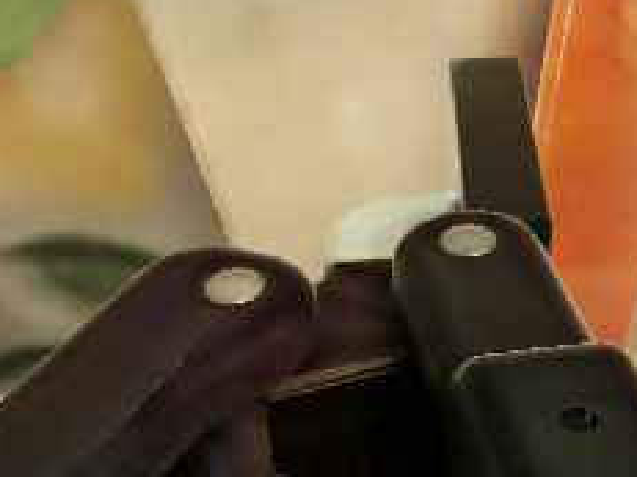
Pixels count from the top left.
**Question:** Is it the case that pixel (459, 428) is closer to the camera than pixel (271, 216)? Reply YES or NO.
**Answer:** YES

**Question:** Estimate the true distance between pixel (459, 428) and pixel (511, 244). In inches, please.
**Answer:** About 0.9 inches apart.

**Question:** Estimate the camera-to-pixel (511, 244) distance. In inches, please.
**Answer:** Depth: 4.9 inches.

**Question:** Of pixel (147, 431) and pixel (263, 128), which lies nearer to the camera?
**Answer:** The nearer one is pixel (147, 431).

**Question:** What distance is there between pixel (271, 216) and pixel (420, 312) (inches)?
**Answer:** Looks like 3.4 inches.

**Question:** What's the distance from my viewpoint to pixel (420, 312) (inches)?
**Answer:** Approximately 4.6 inches.

